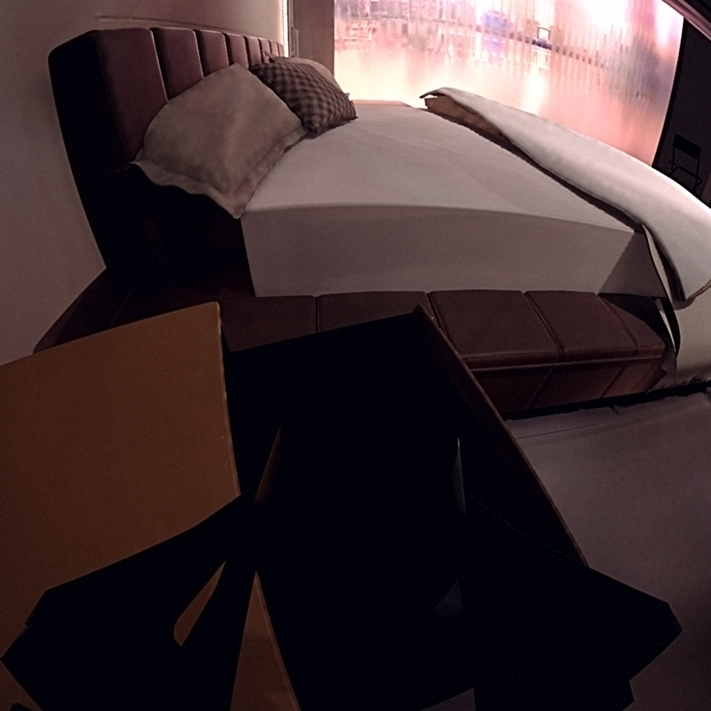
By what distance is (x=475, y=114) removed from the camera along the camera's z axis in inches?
47.56

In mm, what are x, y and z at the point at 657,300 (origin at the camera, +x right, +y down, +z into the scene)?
(700, -128, 584)

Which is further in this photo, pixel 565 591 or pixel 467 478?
pixel 467 478

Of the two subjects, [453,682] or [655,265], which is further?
[655,265]

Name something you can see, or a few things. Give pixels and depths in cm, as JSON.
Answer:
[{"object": "pillow", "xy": [220, 130], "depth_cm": 55.4}, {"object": "white blanket", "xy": [671, 251], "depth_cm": 51.9}]

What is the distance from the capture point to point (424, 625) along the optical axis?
0.218m

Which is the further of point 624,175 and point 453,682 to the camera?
point 624,175

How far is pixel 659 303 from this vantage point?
1.913 feet

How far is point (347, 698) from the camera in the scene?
224mm

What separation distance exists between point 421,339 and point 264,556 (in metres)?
0.428

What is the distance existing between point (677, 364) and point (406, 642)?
86.6 cm

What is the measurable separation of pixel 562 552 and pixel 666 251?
0.695 meters

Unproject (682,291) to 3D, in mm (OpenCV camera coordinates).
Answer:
(725, -142, 518)

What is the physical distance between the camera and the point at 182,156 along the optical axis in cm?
50.4

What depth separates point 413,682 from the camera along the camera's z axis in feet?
0.736

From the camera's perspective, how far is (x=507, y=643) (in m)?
0.066

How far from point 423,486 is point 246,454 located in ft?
1.385

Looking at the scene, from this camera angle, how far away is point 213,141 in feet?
1.750
